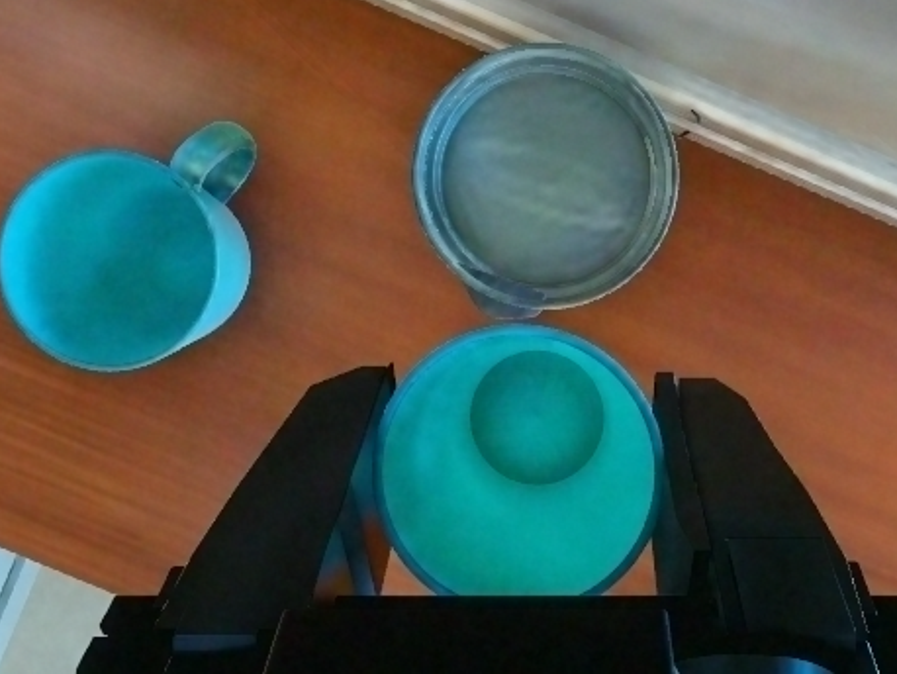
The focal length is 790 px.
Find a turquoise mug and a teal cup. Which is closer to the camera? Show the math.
Turquoise mug: at (155, 267), depth ≈ 24.5 cm
Teal cup: at (572, 479), depth ≈ 15.7 cm
Depths: 15.7 < 24.5
Answer: teal cup
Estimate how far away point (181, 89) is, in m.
0.247
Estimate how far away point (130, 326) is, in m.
0.232
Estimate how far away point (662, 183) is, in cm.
19.6
